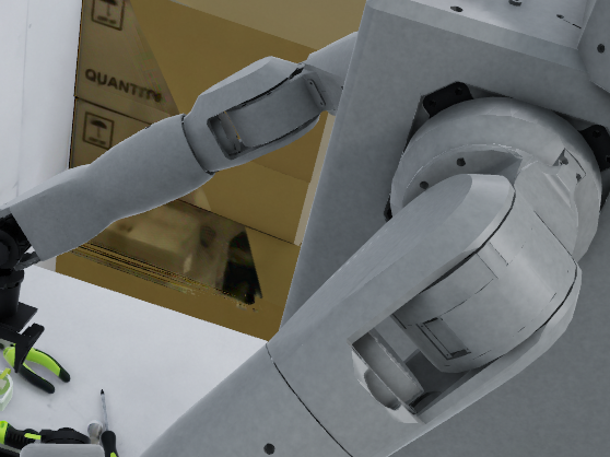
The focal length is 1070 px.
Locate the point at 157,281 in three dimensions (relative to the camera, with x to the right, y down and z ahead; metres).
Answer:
(-0.306, 0.110, 2.212)

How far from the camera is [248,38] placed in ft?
6.932

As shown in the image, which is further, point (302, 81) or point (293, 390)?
point (302, 81)

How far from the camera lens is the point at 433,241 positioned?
27.36 inches

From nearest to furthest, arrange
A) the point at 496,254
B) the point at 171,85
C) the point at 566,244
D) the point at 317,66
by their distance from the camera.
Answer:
the point at 496,254 → the point at 566,244 → the point at 317,66 → the point at 171,85

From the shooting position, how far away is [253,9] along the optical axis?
2170mm

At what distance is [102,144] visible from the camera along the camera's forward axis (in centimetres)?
235.7

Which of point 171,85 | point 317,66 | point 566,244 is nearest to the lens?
point 566,244

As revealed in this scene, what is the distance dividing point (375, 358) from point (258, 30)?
146.5 centimetres

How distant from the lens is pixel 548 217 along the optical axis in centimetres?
75.1

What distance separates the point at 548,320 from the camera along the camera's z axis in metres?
0.705

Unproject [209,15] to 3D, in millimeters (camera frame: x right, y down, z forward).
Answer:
(-189, -418, 2116)

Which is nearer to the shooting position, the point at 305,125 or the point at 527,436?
the point at 527,436

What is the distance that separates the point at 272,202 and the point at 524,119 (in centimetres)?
151.3

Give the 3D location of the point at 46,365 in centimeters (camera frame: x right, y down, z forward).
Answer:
(-42.1, 22.3, 171.1)

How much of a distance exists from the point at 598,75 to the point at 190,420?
1.231 feet

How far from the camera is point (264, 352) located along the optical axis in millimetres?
742

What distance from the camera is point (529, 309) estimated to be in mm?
699

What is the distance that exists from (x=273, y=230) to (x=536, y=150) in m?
1.558

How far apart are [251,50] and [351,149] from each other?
1294 mm

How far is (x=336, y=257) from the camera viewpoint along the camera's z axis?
3.043 ft

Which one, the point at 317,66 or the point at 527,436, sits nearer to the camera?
the point at 527,436

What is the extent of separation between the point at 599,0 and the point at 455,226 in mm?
203
